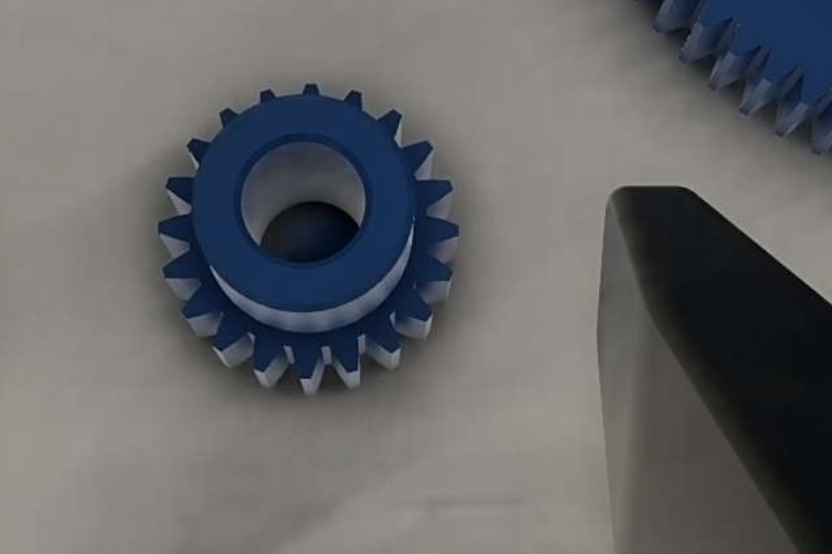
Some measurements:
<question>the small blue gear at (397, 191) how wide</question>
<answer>~2.2 cm.</answer>
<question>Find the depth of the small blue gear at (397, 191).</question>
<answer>~13.2 cm.</answer>
